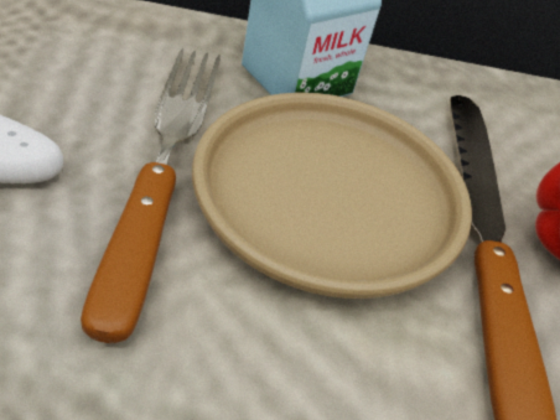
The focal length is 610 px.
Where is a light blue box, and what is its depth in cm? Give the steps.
Position in the image: (286, 30)
Edge pixels: (250, 6), (375, 24)
Apparent size = √((375 − 250)² + (24 − 6)²) = 126 px
Actual size ≈ 6.4 cm
Depth = focal length × actual size ÷ apparent size = 610 × 6.4 ÷ 126 = 31.0 cm
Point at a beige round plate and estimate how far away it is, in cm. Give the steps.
Position in the image: (316, 192)
Edge pixels: (195, 150), (467, 241)
Apparent size = √((467 − 195)² + (241 − 150)²) = 287 px
Actual size ≈ 12.2 cm
Depth = focal length × actual size ÷ apparent size = 610 × 12.2 ÷ 287 = 25.9 cm
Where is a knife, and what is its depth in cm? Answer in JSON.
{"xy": [504, 293], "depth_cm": 24.3}
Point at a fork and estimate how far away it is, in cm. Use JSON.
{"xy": [133, 262], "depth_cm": 23.2}
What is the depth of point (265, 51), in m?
0.320
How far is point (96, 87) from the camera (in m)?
0.319
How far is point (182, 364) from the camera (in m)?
0.217
